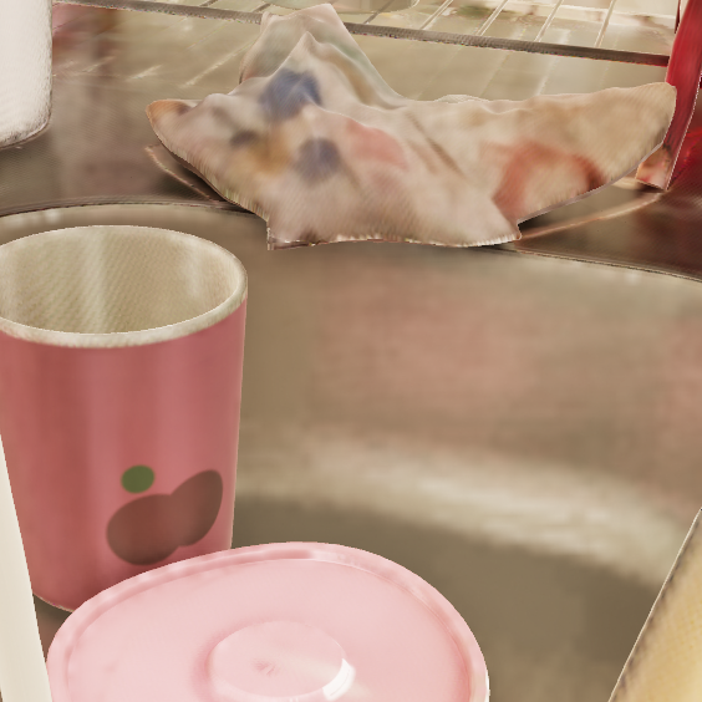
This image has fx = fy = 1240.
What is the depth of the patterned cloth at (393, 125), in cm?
43.6
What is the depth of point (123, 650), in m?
0.335
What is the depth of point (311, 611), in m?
0.353
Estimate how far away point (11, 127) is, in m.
0.468
